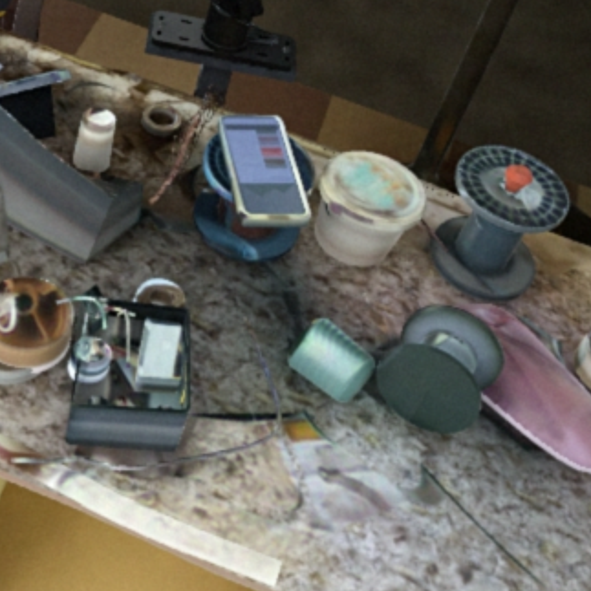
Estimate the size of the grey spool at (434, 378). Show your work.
Actual size: about 13.2 cm
Opposite edges: (410, 422), (470, 313)
Size in the image = sqrt((470 - 410)^2 + (422 - 313)^2) = 124 px
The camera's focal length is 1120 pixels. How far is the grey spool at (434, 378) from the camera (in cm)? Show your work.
Distance = focal length * actual size / size in the image = 1120 * 13.2 / 124 = 119.2 cm
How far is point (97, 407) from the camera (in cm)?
103.6
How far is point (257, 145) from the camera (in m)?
1.277
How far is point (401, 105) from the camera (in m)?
2.829
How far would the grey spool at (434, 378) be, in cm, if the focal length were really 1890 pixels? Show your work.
Distance = focal length * actual size / size in the image = 1890 * 13.2 / 124 = 201.2 cm
